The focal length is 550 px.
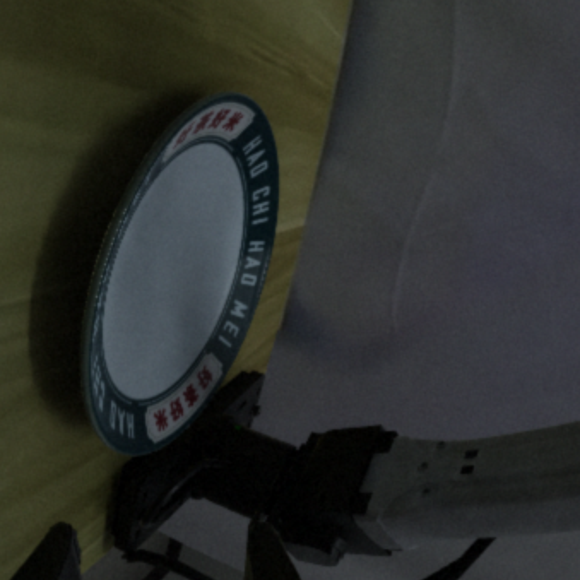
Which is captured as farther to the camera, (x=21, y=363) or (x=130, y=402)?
(x=130, y=402)

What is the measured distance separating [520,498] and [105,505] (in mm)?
233

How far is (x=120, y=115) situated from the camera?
20.4cm

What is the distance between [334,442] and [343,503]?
5.6 cm

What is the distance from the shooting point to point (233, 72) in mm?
286

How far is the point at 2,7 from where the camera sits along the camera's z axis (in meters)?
0.129

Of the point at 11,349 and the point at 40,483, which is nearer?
the point at 11,349

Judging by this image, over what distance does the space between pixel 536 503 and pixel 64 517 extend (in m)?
0.241

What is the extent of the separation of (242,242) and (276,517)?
0.607 feet

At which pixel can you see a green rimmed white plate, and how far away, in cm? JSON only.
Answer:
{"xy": [221, 242], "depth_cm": 31.8}

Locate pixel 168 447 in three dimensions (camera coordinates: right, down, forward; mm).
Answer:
(-74, 104, 341)

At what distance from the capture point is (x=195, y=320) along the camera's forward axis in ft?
1.041

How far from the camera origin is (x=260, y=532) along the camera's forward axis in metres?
0.092

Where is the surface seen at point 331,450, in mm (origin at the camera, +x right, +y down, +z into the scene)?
(29, 108, 360)

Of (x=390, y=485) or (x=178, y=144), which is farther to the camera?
(x=390, y=485)

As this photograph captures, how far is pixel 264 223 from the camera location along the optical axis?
1.123 feet

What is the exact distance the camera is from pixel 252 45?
0.298m

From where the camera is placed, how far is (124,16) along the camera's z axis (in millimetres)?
183
